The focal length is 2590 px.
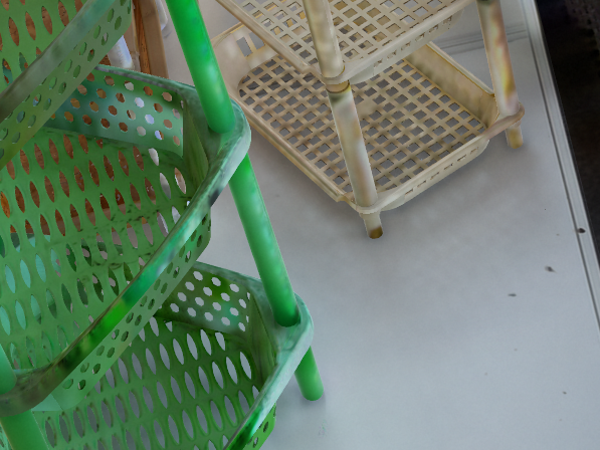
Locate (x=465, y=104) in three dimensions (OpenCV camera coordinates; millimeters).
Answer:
(146, -106, 2281)

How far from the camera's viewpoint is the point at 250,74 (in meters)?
2.369

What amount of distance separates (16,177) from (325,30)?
0.268 metres

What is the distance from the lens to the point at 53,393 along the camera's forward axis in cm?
177.9

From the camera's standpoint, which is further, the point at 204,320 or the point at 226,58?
the point at 226,58

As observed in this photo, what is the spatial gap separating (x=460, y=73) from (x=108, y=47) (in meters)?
0.622

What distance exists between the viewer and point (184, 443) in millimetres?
2036

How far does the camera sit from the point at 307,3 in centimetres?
201.0

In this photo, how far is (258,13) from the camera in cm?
236.8

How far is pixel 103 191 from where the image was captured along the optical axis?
194.6 cm

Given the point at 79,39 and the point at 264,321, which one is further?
the point at 264,321

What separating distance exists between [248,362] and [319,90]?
13.69 inches

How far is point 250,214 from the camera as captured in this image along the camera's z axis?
193.0 cm

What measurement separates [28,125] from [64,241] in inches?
9.53

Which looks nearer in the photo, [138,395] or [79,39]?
[79,39]

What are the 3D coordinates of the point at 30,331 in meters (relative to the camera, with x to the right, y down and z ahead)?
(-0.193, 0.077, 1.858)

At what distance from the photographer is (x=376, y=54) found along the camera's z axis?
207.2cm
